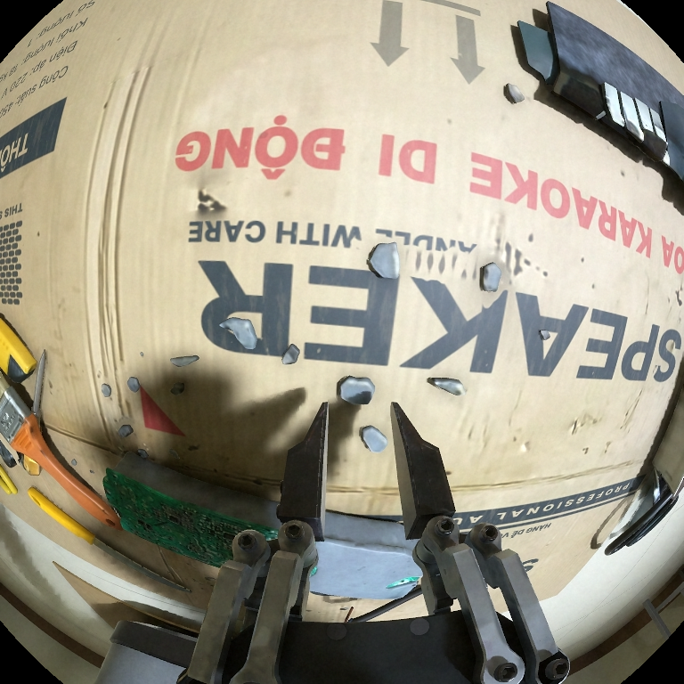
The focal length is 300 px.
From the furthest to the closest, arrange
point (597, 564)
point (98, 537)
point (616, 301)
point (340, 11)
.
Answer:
point (597, 564) → point (98, 537) → point (616, 301) → point (340, 11)

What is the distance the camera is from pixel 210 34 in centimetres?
10.0

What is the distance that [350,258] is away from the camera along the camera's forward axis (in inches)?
5.52

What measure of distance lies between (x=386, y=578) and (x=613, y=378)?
216 mm

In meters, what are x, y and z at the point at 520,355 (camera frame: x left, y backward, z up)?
(-0.102, -0.154, -0.008)

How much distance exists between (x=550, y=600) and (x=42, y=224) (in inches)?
29.88

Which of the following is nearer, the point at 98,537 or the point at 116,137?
the point at 116,137

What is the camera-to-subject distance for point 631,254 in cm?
13.5

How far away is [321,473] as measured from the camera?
9.1 cm

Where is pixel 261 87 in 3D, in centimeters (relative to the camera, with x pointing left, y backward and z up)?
(4.2, -11.4, 13.1)

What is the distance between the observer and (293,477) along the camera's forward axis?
89 mm

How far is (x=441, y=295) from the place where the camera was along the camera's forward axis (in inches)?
5.70

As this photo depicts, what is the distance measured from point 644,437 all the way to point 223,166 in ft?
1.302

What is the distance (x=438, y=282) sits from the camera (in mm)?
143

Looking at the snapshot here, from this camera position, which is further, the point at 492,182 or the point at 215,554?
the point at 215,554

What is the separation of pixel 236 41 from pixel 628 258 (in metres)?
0.280

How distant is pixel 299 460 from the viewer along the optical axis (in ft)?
0.314

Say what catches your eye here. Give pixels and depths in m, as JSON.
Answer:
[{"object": "dark jagged debris", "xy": [578, 93], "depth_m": 0.095}, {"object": "orange handled paint brush", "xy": [25, 427], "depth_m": 0.144}, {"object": "black handled shears", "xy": [612, 548], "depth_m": 0.185}]
